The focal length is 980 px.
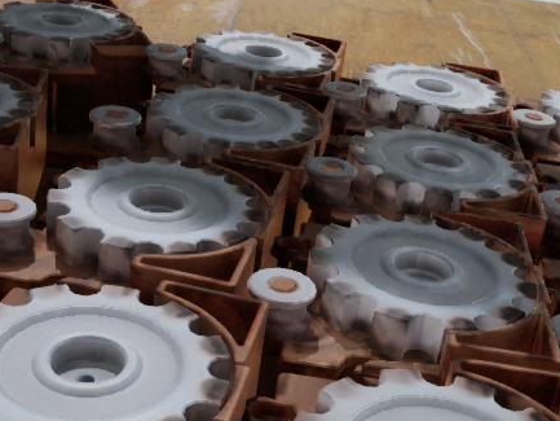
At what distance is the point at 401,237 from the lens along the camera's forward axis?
212 mm

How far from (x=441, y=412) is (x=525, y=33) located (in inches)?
14.91

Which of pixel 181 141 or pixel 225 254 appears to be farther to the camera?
pixel 181 141

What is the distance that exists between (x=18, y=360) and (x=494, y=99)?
0.191 meters

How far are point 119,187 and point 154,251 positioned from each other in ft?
0.090

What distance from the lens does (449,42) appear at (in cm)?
46.7

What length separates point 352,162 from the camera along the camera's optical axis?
0.814ft

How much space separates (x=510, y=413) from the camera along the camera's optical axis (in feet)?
0.518

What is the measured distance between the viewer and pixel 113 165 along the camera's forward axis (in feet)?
0.735

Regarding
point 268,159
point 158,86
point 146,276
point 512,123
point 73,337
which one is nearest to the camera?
point 73,337

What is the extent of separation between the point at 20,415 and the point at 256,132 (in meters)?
0.127

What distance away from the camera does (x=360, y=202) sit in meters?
0.243

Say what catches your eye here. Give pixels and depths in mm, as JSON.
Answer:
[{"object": "notched wheel", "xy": [105, 394], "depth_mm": 151}]

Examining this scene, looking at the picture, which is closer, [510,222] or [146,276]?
[146,276]

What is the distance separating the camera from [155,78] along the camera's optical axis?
0.996 feet

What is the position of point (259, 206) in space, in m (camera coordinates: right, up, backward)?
(-0.005, 0.001, -0.220)

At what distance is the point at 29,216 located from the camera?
197 millimetres

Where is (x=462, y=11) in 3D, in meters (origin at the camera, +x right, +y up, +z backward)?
(0.098, 0.107, -0.527)
